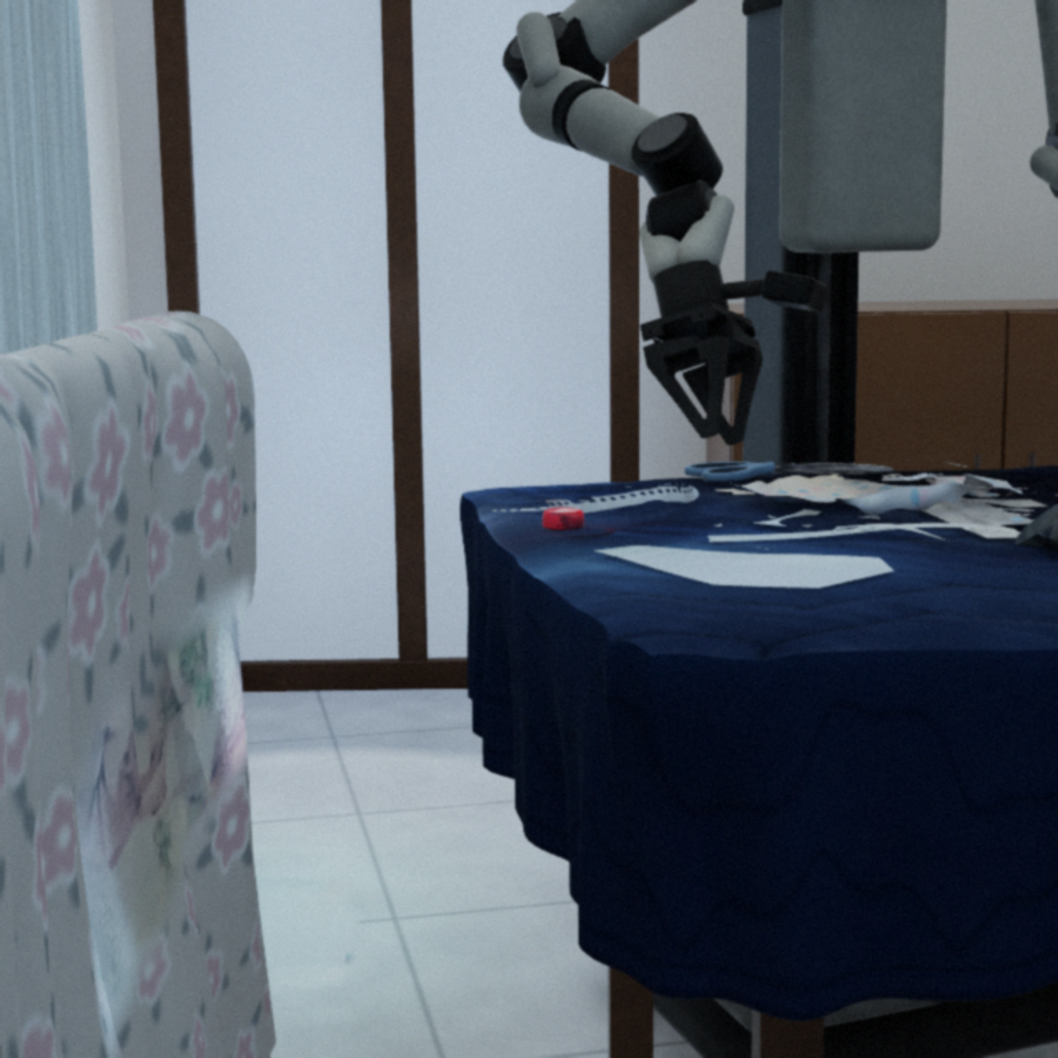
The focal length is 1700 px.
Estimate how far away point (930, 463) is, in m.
3.134
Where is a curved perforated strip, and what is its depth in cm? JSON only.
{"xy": [688, 498], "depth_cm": 161.0}
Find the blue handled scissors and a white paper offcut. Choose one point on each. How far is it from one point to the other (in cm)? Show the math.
Blue handled scissors: at (736, 473), depth: about 172.6 cm
White paper offcut: at (739, 565), depth: about 130.3 cm
Difference across the image: about 9.8 cm
Depth difference = 172.6 - 130.3 = 42.3 cm
Straight-line distance = sqrt(difference across the image^2 + depth difference^2) = sqrt(9.8^2 + 42.3^2) = 43.4 cm
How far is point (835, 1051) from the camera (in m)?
1.813
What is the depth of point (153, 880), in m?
1.299
